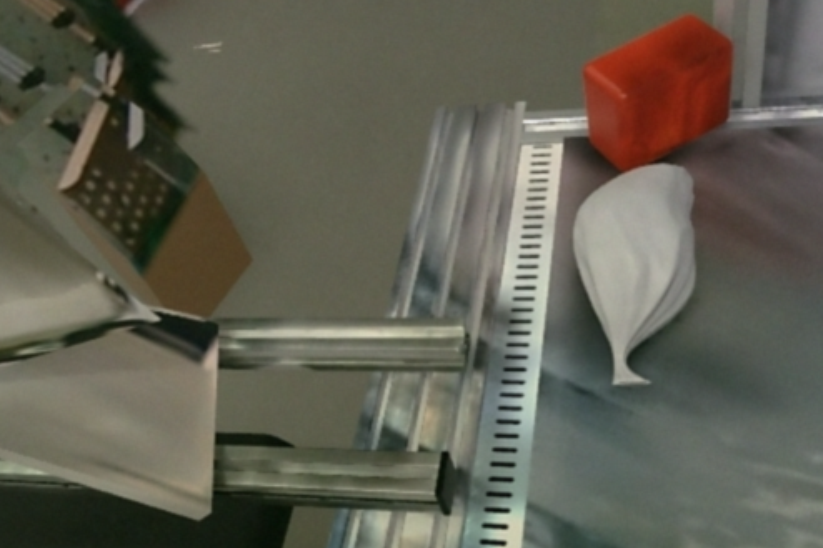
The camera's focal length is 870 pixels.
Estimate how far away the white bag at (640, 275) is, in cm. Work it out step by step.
True span ≈ 8.0 cm
Opposite edges: (581, 275), (694, 275)
Apparent span = 694 - 581 = 113 px
Distance from the camera = focal length * true span / apparent span = 870 * 8.0 / 113 = 61.6 cm
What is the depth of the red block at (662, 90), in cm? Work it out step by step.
True span ≈ 12.9 cm
Opposite edges: (588, 128), (732, 55)
Apparent span = sqrt((732 - 588)^2 + (128 - 55)^2) = 161 px
Distance from the camera = focal length * true span / apparent span = 870 * 12.9 / 161 = 69.7 cm
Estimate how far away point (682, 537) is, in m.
0.530
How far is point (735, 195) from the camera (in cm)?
70.2
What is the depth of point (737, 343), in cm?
61.1
